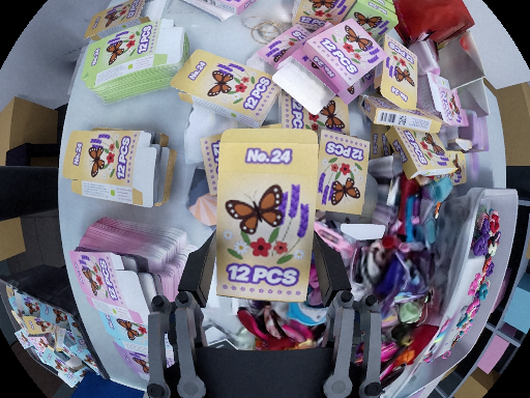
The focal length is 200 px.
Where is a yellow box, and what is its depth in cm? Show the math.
Pixel: (266, 235)
Edge pixels: (216, 212), (314, 216)
Size in pixels = sqrt((314 - 216)**2 + (216 - 212)**2) = 98 px
Actual size ~ 6.5 cm
Depth = focal length * actual size / size in pixels = 200 * 6.5 / 98 = 13.3 cm
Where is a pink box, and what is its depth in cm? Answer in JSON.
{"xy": [313, 88], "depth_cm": 20.3}
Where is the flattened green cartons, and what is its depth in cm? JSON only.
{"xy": [134, 53], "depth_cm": 16.4}
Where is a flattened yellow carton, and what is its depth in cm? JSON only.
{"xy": [92, 163], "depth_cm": 18.5}
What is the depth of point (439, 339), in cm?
25.4
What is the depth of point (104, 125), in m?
0.213
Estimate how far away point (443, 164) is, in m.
0.181
